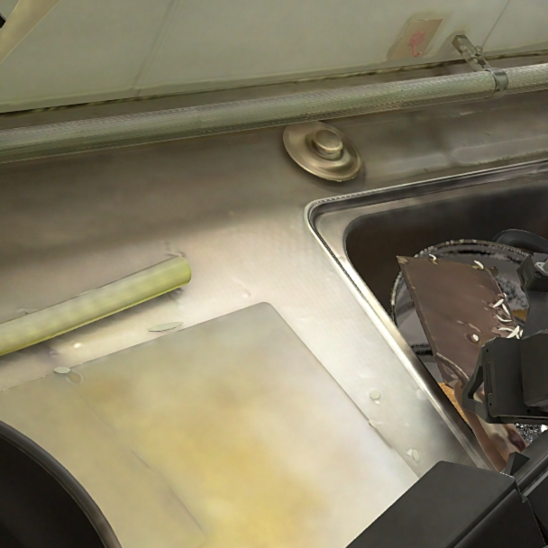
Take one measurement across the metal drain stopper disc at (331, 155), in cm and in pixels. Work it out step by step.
Actual size ≈ 8.5 cm
Edges: (283, 131), (361, 170)
Size in pixels = √((361 − 283)² + (170 − 131)²) = 87 px
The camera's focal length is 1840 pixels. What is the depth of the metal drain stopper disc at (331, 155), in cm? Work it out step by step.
Distance = focal length × actual size ÷ size in pixels = 1840 × 8.5 ÷ 87 = 179.8 cm
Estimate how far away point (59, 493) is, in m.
1.285
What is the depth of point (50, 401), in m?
1.447
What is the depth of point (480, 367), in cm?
155.6
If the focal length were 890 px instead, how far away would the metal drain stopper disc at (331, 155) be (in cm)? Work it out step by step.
Distance = focal length × actual size ÷ size in pixels = 890 × 8.5 ÷ 87 = 87.0 cm
